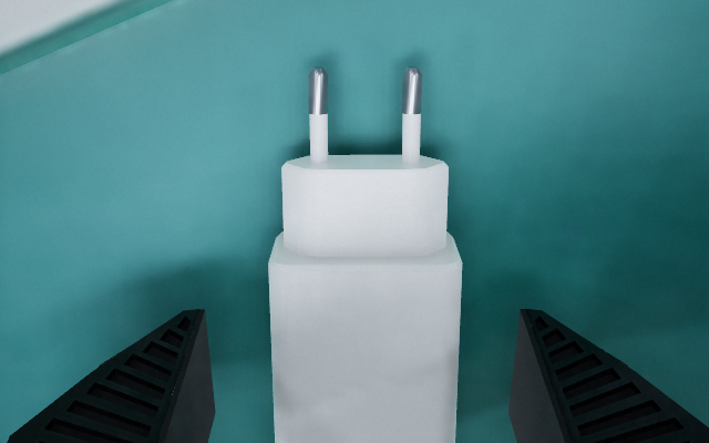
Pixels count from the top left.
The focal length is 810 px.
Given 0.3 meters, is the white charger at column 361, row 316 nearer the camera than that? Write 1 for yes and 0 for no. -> 1
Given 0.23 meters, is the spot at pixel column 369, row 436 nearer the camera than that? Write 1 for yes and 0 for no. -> 1
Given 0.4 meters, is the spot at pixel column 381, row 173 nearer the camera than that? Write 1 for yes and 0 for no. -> 1
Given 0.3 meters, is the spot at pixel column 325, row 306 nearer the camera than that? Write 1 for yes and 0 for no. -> 1
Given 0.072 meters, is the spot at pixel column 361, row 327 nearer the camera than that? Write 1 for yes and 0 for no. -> 0
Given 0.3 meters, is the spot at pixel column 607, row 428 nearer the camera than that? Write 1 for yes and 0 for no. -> 1
